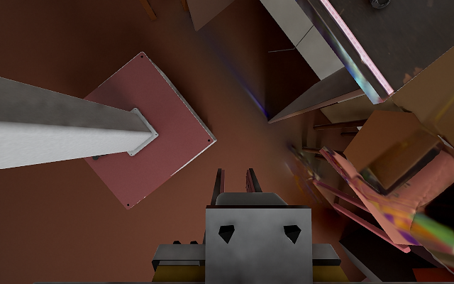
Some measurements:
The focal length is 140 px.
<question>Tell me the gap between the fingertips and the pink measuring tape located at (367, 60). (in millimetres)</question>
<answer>The pink measuring tape located at (367, 60) is 348 mm away.</answer>
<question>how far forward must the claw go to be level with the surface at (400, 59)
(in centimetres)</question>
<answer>19.3 cm or so.</answer>
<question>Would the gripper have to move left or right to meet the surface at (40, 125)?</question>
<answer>Left, I think.</answer>
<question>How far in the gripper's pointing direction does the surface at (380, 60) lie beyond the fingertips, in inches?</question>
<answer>Estimated 7.6 in.</answer>
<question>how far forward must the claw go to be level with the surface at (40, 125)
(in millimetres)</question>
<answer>154 mm or so.</answer>
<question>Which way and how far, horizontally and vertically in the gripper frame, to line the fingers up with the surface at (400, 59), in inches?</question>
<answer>To center the surface at (400, 59) on the tool axis, the gripper moves 12.8 in right and 5.2 in up.</answer>
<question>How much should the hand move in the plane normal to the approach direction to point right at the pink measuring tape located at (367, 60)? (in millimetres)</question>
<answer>Aligning the claw with the pink measuring tape located at (367, 60) in the gripper's own frame takes 261 mm right and 129 mm up.</answer>
